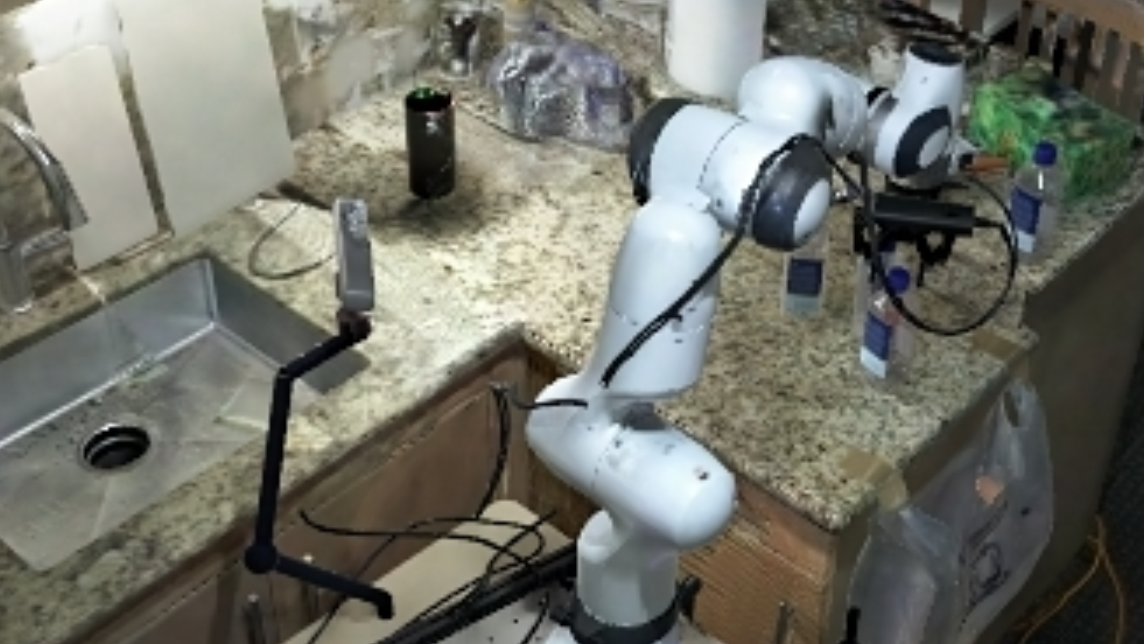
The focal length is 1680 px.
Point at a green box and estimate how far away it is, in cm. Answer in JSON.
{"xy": [1019, 110], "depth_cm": 257.0}
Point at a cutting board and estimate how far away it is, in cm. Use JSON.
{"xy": [176, 75], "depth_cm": 242.4}
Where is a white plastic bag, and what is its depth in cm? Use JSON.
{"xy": [932, 596], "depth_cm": 225.5}
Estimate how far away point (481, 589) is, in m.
1.978
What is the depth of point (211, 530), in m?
2.044
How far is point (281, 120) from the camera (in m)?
2.600
